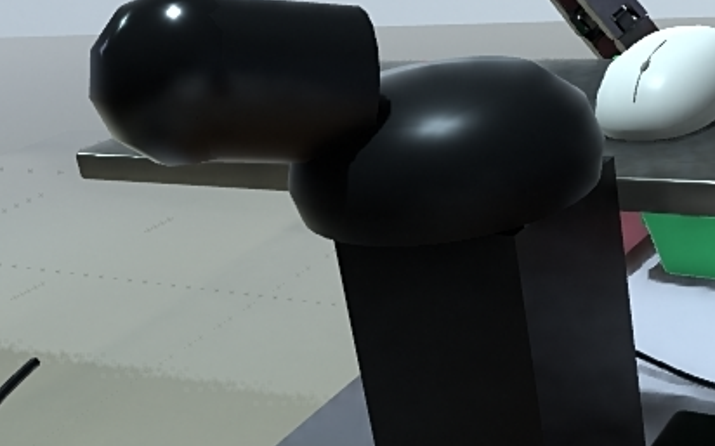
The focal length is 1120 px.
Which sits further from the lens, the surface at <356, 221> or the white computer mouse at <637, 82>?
The white computer mouse at <637, 82>.

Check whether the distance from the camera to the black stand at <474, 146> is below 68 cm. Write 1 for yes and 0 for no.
1

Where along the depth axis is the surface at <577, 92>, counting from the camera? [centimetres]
Around 41.7 cm.

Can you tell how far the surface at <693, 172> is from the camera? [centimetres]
Around 43.3 cm.

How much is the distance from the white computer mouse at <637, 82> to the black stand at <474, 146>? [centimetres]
Around 14.0 cm.

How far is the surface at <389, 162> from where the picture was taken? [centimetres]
Around 38.2 cm.

